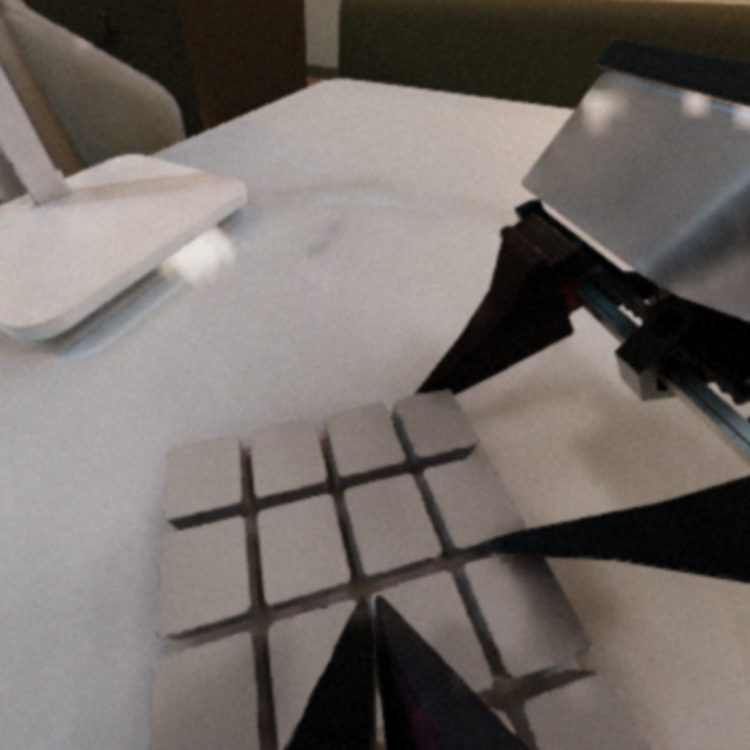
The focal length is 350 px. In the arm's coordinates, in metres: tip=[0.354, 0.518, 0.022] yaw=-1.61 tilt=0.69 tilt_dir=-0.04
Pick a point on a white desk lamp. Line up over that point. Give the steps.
White desk lamp: pixel (53, 265)
Where the gripper would land: (358, 636)
Gap right in the image: about -0.193 m
Gap up in the image: about 0.188 m
Image right, in the arm's axes = (cos(yaw), sin(yaw)) = (cos(-1.61), sin(-1.61)) = (-0.039, -0.999)
Image up, in the arm's axes = (-sin(yaw), cos(yaw)) = (0.999, -0.039)
Move = gap right * image right + gap up * image up = -0.193 * (-0.039, -0.999) + 0.188 * (0.999, -0.039) = (0.195, 0.185) m
New position = tip + move = (0.354, 0.518) + (0.195, 0.185) = (0.549, 0.703) m
Distance to move = sqrt(0.195^2 + 0.185^2) = 0.269 m
Lined up already (within 0.02 m)? 0.269 >= 0.02, so no
